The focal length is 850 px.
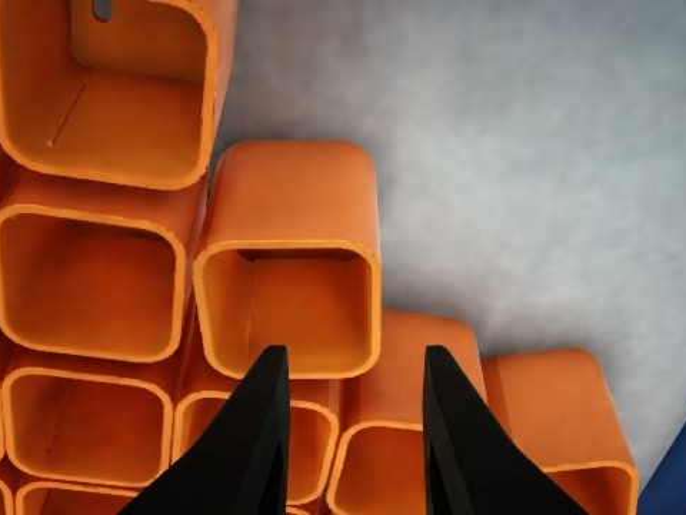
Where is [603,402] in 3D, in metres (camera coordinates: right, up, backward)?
(0.057, -0.032, -0.186)

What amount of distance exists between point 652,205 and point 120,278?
0.361 feet

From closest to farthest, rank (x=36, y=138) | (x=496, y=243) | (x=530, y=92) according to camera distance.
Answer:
(x=36, y=138)
(x=530, y=92)
(x=496, y=243)

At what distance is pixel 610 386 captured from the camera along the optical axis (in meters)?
0.209

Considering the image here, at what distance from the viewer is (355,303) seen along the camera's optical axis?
0.560ft

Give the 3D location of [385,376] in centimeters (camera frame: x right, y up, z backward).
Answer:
(0.9, -2.5, -17.5)

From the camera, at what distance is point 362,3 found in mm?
151

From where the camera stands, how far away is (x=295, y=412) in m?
0.199

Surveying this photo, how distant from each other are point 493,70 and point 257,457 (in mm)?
89

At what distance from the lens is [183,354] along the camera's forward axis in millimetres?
174

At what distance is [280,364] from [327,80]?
0.060 meters

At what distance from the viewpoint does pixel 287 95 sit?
0.530 ft

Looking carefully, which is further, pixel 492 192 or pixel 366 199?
pixel 492 192

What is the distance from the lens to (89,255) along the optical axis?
0.174 metres

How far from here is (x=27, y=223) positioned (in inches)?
6.06

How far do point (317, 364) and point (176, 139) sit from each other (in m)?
0.049

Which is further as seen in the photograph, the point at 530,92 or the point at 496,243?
the point at 496,243
